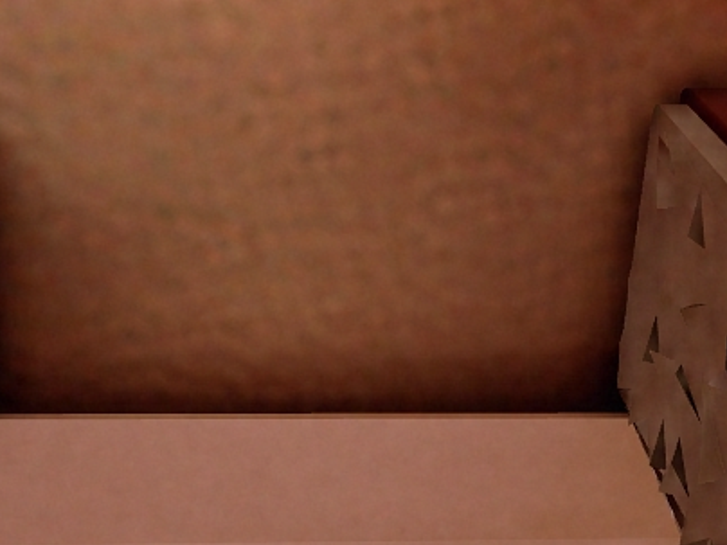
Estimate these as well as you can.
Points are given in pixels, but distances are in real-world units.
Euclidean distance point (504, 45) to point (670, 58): 1 cm
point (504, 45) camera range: 7 cm
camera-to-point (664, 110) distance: 7 cm
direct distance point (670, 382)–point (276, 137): 3 cm
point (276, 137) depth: 7 cm
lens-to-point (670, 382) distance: 6 cm
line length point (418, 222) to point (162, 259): 2 cm
